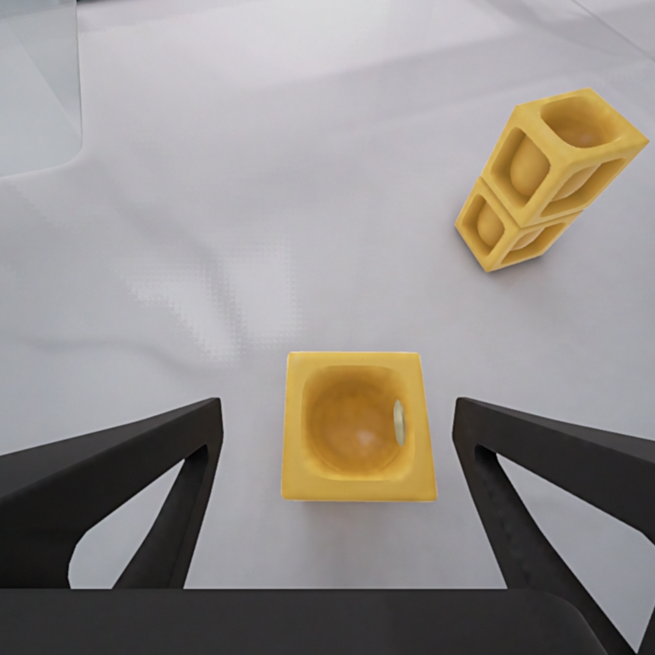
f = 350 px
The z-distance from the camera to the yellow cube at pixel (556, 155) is 0.160 m.
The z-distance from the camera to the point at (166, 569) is 0.073 m.
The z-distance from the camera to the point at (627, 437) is 0.060 m.
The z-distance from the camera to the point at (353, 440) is 0.119 m.
